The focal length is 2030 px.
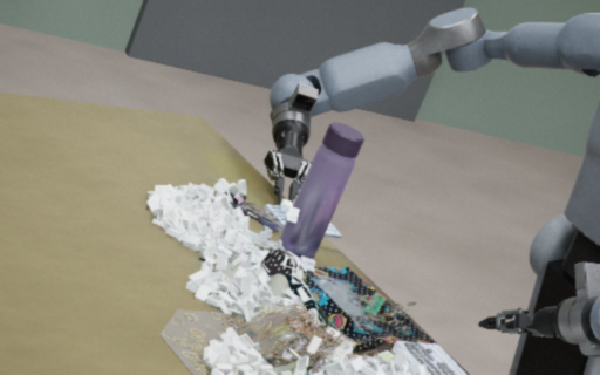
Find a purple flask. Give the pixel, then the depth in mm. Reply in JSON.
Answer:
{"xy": [326, 189], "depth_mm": 3604}

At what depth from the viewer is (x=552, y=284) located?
3.767 m

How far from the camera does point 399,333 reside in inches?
138.19

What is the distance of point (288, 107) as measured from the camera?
155.73 inches

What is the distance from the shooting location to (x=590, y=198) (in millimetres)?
3655

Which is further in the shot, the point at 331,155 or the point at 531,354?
the point at 531,354

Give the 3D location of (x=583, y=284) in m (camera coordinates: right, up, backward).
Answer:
(0.446, -0.152, -3.200)

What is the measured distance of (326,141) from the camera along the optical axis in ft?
11.789

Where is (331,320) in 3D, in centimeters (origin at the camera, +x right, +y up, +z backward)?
(5.2, -22.4, -342.0)

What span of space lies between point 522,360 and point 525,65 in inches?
22.23

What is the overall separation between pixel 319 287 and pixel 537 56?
71.8 cm

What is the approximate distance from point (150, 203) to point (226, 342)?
0.508m

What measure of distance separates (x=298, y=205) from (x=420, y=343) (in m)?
0.364

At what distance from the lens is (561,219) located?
3.794 metres

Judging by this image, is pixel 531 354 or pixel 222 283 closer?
pixel 222 283

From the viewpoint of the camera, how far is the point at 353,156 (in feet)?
11.788

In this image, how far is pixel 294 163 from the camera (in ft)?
12.756

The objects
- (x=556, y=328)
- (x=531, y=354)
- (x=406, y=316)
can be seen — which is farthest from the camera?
(x=531, y=354)
